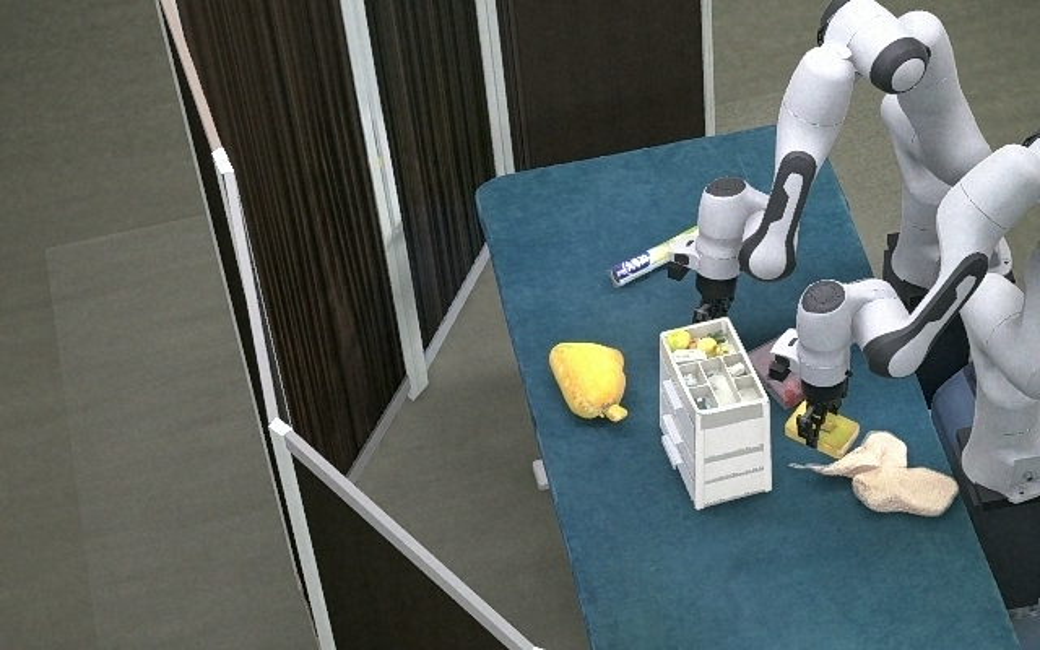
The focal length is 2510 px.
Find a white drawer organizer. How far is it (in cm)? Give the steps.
Position in the image: (701, 452)
Edge pixels: (692, 325), (734, 498)
Apparent span = sqrt((734 - 692)**2 + (498 - 325)**2) = 178 px
Physical span ~ 31.7 cm
Distance = focal length * physical span / apparent span = 2510 * 31.7 / 178 = 447.0 cm
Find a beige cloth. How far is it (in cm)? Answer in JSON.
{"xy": [871, 485], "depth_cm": 440.3}
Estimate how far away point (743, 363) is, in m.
4.373
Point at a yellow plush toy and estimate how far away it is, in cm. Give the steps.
Position in the image: (592, 364)
Edge pixels: (557, 381), (625, 381)
Apparent span = 625 - 557 = 68 px
Physical span ~ 12.6 cm
Distance = focal length * physical span / apparent span = 2510 * 12.6 / 68 = 465.1 cm
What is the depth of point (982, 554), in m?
4.334
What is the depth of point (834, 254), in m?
4.841
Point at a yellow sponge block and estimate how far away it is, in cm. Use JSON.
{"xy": [831, 447], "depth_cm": 425.1}
